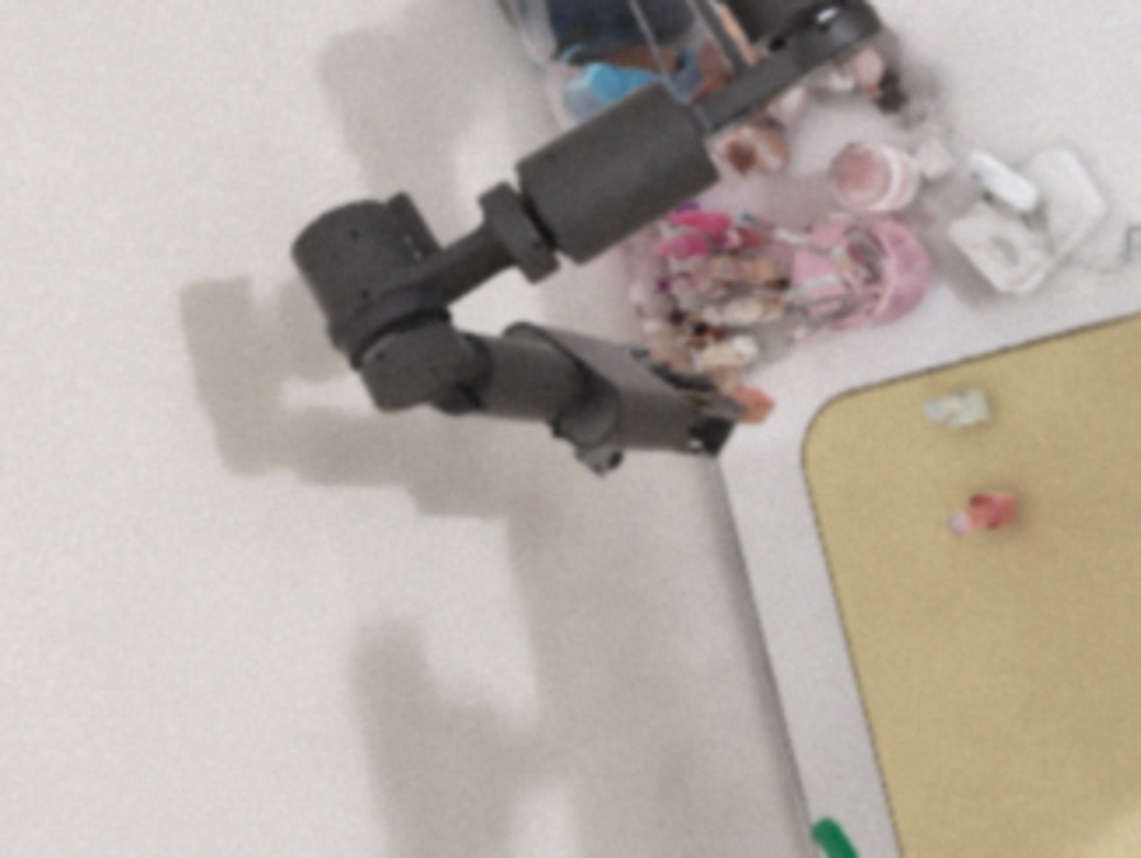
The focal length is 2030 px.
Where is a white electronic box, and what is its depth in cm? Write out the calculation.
Pixel: (988, 250)
Edges: (966, 257), (1070, 152)
Apparent size = sqrt((1070 - 966)^2 + (257 - 152)^2) = 148 px
True size ≈ 11.6 cm
Distance from the camera = focal length * true size / apparent size = 2030 * 11.6 / 148 = 159.1 cm
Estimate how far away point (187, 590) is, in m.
1.130
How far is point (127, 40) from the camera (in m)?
1.201
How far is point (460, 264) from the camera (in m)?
1.067
